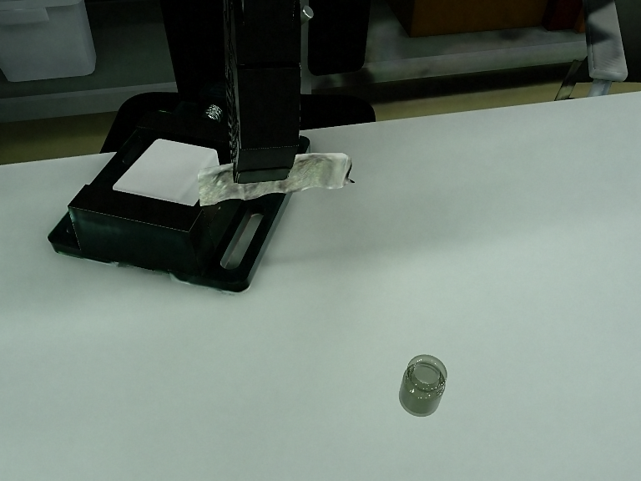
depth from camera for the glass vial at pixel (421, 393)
~27 centimeters
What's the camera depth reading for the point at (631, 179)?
~41 centimeters
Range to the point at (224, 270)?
~33 centimeters
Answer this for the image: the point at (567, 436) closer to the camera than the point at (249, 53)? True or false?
False
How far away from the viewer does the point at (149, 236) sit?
~32 centimeters
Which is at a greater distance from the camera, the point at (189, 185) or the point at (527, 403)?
The point at (189, 185)
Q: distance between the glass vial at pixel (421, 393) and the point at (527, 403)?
~6 centimeters
